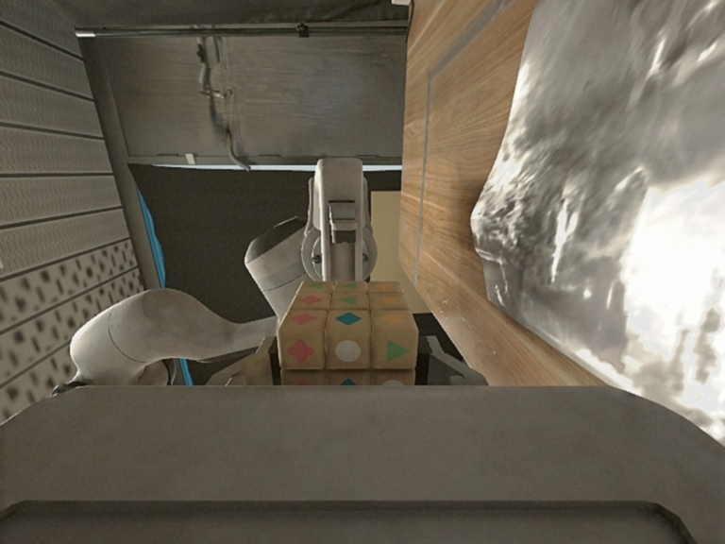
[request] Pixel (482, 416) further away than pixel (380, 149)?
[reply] No.
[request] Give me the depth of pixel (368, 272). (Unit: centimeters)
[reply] Approximately 34.9 cm.
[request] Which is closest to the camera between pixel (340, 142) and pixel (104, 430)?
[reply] Pixel (104, 430).
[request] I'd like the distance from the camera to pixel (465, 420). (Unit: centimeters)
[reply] Approximately 8.4 cm.
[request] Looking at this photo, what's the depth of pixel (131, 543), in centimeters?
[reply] Approximately 5.9 cm.
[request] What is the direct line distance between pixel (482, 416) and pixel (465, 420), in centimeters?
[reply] Approximately 0.6 cm.
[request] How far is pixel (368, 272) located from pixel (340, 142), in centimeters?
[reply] Approximately 178.5 cm.
